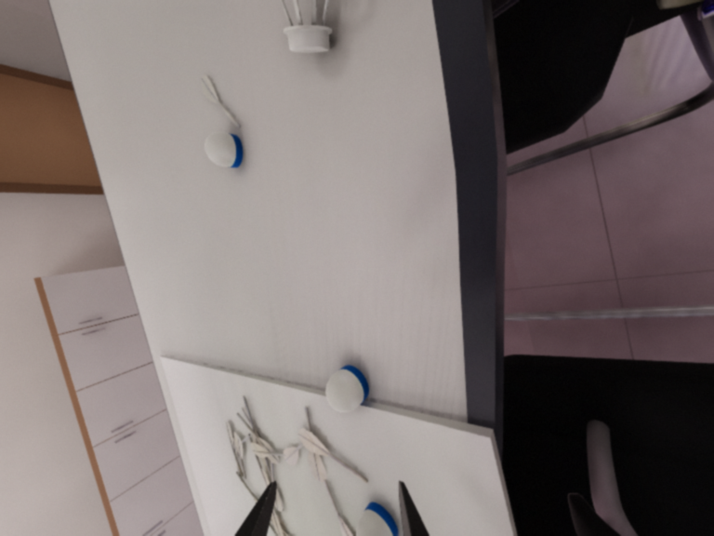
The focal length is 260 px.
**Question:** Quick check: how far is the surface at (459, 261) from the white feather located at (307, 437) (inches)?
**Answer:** They're about 7.9 inches apart.

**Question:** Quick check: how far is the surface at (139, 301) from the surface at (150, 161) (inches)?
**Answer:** They're about 13.3 inches apart.

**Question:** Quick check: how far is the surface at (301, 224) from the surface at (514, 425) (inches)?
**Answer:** They're about 17.1 inches apart.

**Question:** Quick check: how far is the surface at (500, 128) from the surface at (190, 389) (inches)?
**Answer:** They're about 20.8 inches apart.

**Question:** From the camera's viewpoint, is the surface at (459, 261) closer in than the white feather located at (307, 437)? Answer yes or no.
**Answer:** Yes.

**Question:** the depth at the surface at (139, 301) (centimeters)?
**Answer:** 54.2 centimeters from the camera.

